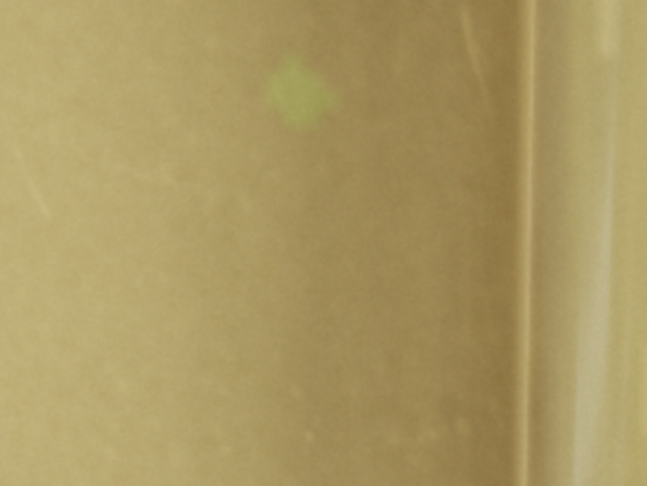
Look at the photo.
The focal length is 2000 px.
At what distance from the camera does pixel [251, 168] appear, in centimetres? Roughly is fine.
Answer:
about 8 centimetres
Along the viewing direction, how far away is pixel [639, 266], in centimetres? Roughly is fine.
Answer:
about 6 centimetres
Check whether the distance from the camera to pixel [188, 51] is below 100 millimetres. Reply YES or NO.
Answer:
YES
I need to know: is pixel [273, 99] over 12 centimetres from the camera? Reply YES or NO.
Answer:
NO
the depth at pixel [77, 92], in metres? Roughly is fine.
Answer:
about 0.08 metres
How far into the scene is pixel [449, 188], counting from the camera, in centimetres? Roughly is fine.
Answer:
about 8 centimetres
